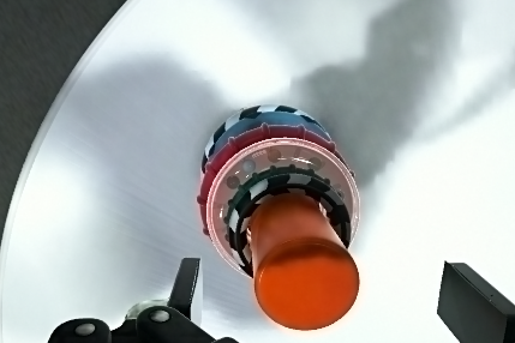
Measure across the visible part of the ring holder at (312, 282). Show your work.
Actual span ≈ 3.9 cm
Edge pixels: (254, 292), (338, 236)
Apparent span = sqrt((338 - 254)^2 + (292 - 236)^2) = 101 px
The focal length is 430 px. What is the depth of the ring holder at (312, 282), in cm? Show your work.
Distance from the camera = focal length * actual span / apparent span = 430 * 3.9 / 101 = 16.6 cm
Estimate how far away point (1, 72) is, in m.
1.381
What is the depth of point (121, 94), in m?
0.336
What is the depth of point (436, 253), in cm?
36.5
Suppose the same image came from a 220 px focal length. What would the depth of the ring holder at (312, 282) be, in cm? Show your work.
Distance from the camera = focal length * actual span / apparent span = 220 * 3.9 / 101 = 8.5 cm
